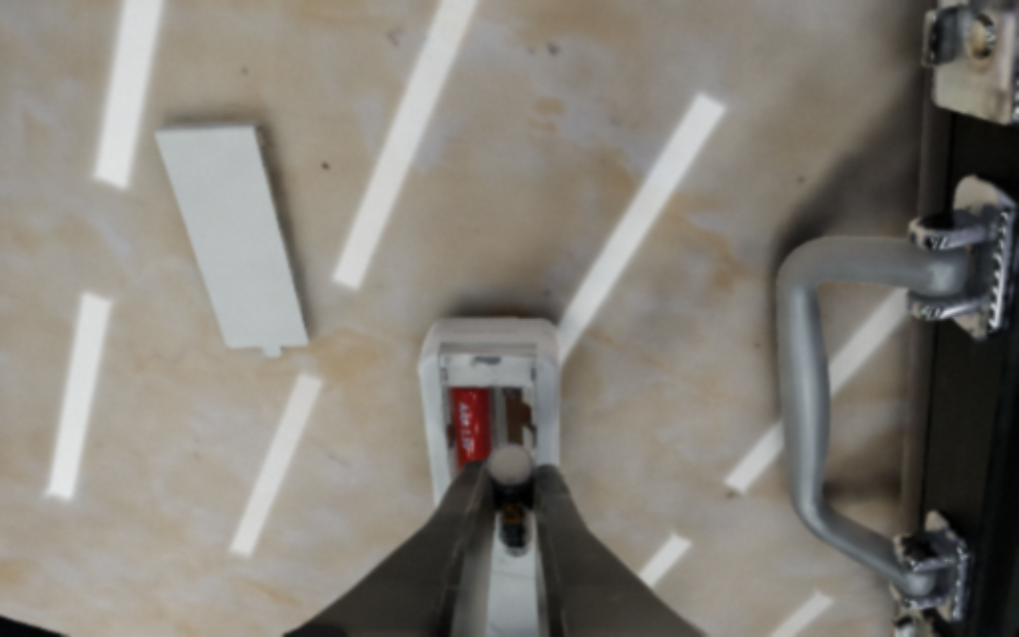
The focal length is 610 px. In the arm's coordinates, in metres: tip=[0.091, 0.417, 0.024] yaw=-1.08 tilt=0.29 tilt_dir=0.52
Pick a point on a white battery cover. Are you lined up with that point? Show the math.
White battery cover: pixel (196, 166)
Where the gripper would land: (513, 377)
Offset right in the image ≈ -0.074 m
Offset up in the image ≈ 0.057 m
Image right, in the arm's axes = (cos(yaw), sin(yaw)) = (cos(-1.08), sin(-1.08)) = (0.471, -0.882)
Image up, in the arm's axes = (-sin(yaw), cos(yaw)) = (0.882, 0.471)
Move = offset right × image right + offset up × image up = -0.074 × (0.471, -0.882) + 0.057 × (0.882, 0.471) = (0.015, 0.092) m
New position = tip + move = (0.091, 0.417) + (0.015, 0.092) = (0.106, 0.509) m
Distance to move = √(0.015² + 0.092²) = 0.093 m
Lined up (within 0.02 m)? 0.093 ≥ 0.02, so no
